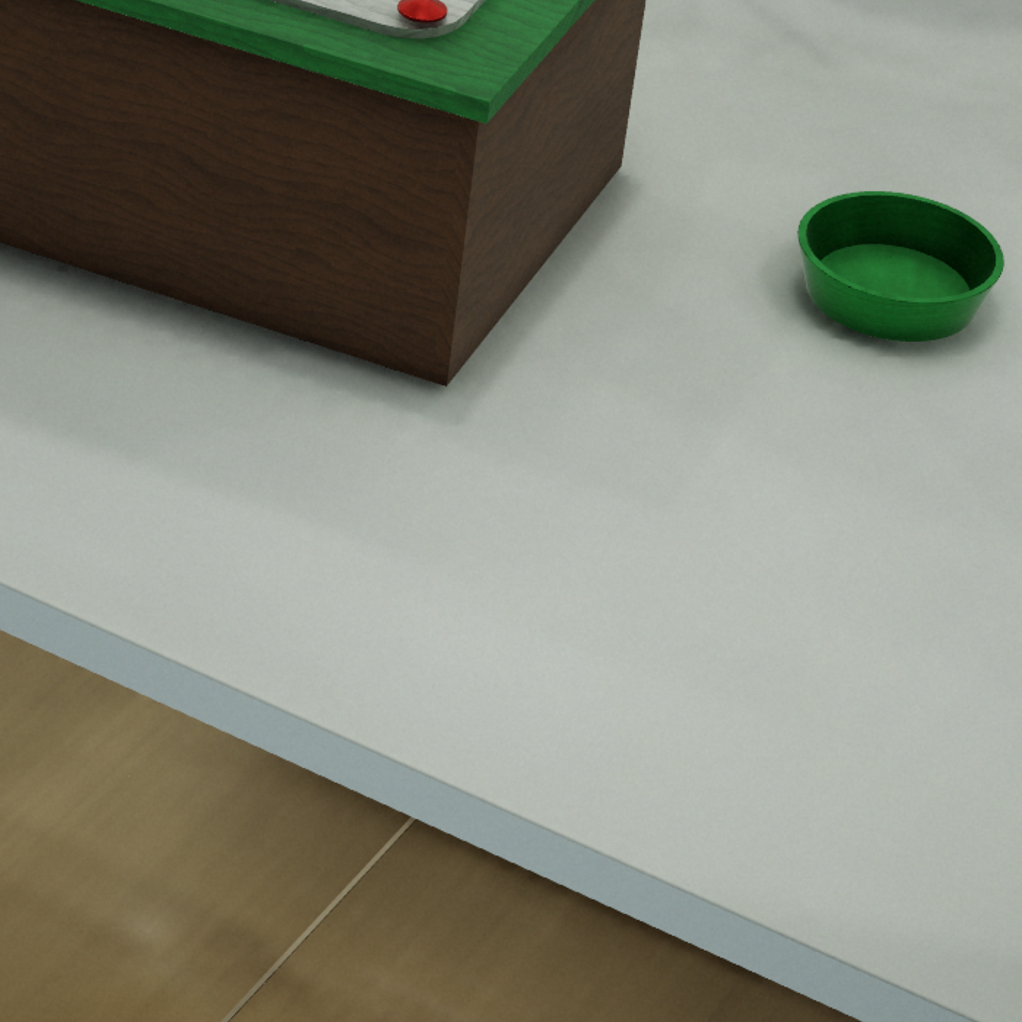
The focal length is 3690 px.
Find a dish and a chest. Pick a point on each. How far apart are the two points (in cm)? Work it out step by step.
Dish: at (886, 286), depth ≈ 128.4 cm
Chest: at (72, 76), depth ≈ 120.5 cm
Difference across the image ≈ 28.3 cm
Depth difference = 128.4 - 120.5 = 7.9 cm
Distance = √(difference across the image² + depth difference²) = √(28.3² + 7.9²) = 29.4 cm
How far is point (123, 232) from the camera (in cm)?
123.0
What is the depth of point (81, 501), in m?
1.139
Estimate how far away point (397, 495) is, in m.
1.159
